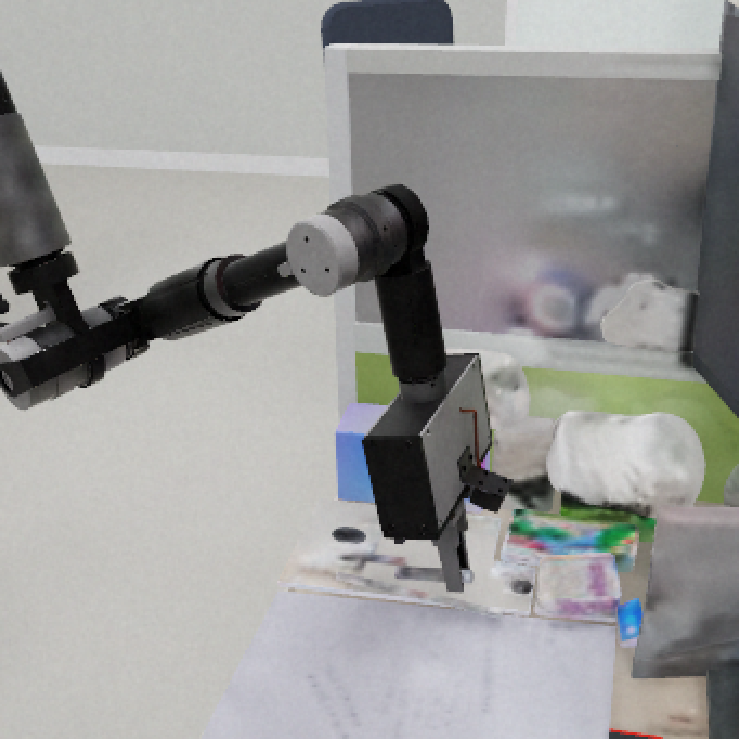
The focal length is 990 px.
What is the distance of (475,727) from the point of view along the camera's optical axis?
0.723 metres

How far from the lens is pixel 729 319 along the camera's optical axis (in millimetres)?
856

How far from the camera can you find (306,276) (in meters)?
0.665

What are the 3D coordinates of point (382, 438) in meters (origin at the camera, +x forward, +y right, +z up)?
(0.690, 0.009, -0.050)

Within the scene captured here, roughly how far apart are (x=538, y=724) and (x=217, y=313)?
40.6cm

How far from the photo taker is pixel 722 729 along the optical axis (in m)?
0.709

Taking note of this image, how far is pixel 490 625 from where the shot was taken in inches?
32.75

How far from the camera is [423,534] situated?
709 mm

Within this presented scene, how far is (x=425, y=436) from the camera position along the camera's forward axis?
691mm

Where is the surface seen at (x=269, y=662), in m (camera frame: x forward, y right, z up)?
(0.793, -0.081, -0.241)

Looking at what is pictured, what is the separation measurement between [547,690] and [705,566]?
18.0 cm

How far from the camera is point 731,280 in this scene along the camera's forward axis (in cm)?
84.6

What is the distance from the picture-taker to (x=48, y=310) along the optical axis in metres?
0.893

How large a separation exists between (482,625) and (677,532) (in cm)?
19.1

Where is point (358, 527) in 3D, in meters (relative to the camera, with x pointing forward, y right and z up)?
(0.963, -0.010, -0.158)
